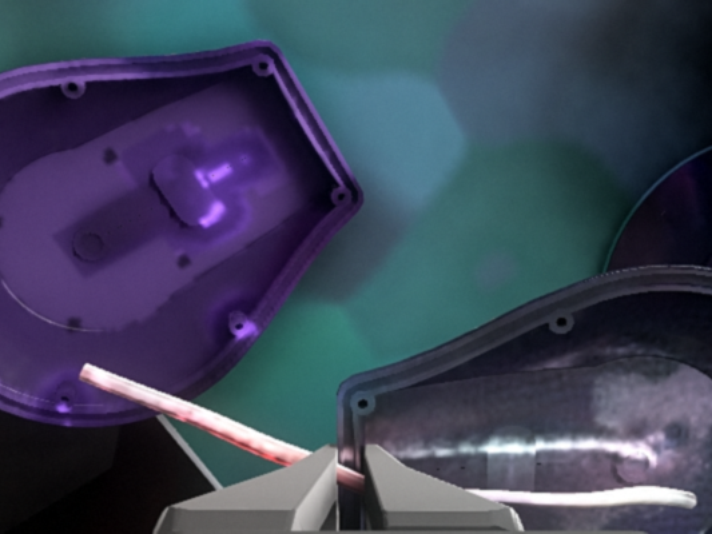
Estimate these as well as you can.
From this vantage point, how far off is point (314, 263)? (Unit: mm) roughly 255 millimetres
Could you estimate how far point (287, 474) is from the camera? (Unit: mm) roughly 154 millimetres
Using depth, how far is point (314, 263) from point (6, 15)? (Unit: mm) roughly 102 millimetres
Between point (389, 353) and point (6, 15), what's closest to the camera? point (6, 15)
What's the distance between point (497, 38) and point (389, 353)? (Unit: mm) roughly 97 millimetres
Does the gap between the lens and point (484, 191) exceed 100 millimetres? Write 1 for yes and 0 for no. 1
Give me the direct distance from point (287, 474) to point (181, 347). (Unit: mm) roughly 102 millimetres
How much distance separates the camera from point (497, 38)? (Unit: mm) roughly 242 millimetres
